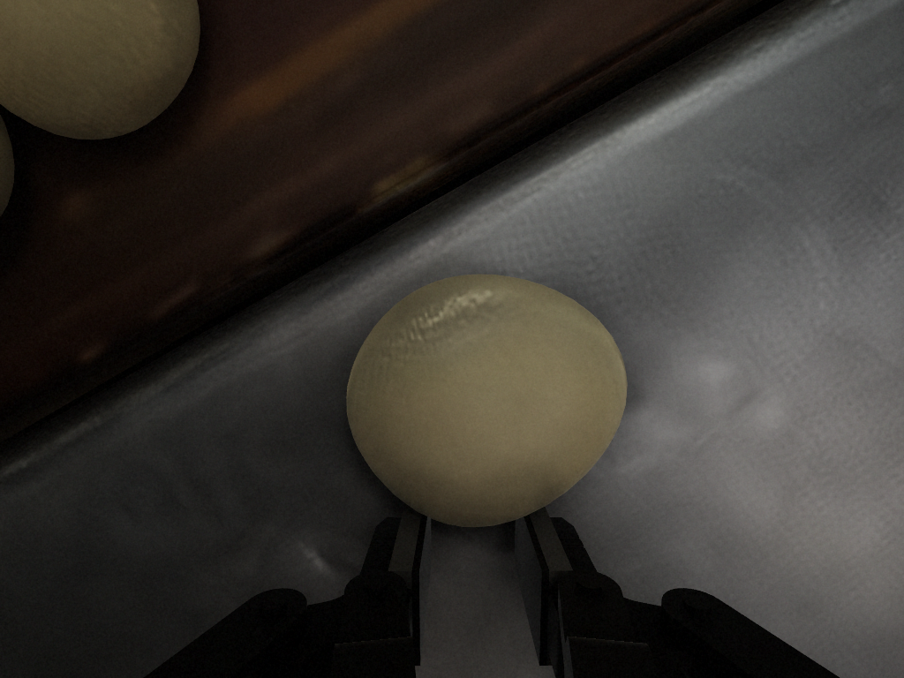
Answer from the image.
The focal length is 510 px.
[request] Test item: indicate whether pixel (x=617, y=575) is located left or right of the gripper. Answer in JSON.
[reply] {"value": "right"}
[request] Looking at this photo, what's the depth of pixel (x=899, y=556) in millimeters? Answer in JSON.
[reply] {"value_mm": 152}
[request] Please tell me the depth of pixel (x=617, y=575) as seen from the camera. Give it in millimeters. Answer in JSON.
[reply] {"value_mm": 152}
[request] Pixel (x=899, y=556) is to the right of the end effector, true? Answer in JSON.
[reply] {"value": true}
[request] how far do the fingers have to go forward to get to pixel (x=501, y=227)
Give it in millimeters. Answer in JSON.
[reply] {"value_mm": 14}
